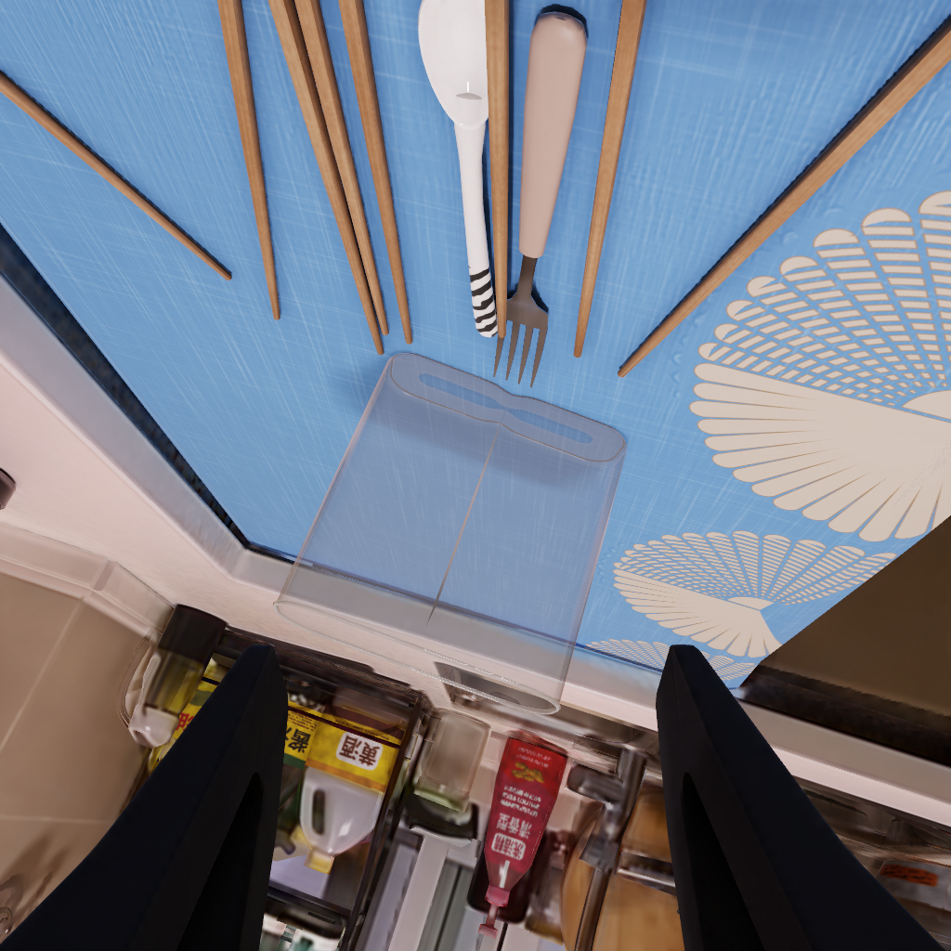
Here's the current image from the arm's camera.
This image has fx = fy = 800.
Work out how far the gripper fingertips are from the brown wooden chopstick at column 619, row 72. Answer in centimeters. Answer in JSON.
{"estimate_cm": 19.5}
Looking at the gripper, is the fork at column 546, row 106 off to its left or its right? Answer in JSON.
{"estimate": "right"}
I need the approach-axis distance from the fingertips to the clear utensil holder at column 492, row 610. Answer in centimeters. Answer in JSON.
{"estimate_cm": 16.7}
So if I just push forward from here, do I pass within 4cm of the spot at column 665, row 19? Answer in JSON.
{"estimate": false}
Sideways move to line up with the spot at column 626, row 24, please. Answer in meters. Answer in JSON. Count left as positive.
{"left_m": -0.042}
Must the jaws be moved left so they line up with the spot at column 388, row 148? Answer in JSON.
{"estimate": true}
